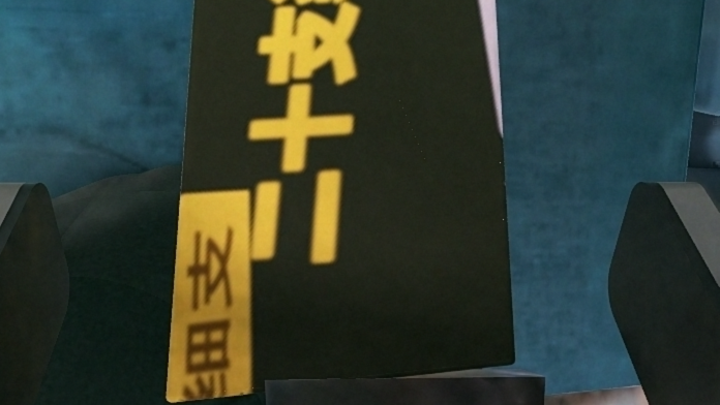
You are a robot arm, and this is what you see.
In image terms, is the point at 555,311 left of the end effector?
no
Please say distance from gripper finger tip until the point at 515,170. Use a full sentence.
From the end effector fingertips to the point at 515,170 it is 24.7cm.
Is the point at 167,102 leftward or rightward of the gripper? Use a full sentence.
With respect to the fingers, the point at 167,102 is located on the left.
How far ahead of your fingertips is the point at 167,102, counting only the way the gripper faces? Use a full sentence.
To be level with the point at 167,102, the gripper must still advance 20.3cm.
